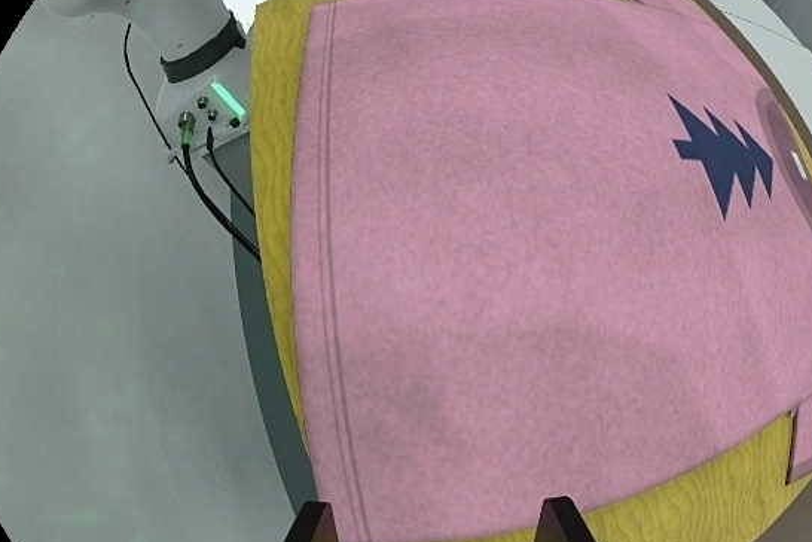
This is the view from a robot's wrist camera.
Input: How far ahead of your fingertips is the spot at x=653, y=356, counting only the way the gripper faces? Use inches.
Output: Around 2.0 inches forward.
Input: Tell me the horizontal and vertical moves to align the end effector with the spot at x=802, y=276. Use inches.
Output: 9.5 inches right and 2.5 inches up should do it.
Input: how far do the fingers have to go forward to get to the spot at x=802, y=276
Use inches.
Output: 2.3 inches in the pointing direction.
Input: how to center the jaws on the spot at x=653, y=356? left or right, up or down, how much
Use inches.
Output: Shift it 3.7 inches right and 1.0 inches up.
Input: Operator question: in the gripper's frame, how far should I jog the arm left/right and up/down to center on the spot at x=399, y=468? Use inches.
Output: The in-plane displacement from the gripper axis to the spot at x=399, y=468 amounts to 0.5 inches left and 0.5 inches down.
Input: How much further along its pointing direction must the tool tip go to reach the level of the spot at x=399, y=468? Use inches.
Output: The spot at x=399, y=468: 1.7 inches.
